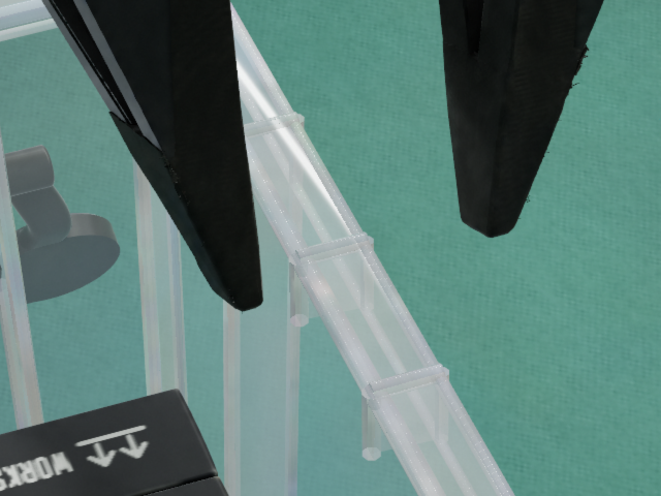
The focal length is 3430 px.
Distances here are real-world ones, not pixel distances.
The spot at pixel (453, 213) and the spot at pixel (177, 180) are 0.297 meters apart.
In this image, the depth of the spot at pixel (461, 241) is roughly 0.747 meters.
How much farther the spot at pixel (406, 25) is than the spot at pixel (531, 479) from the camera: 0.107 meters.
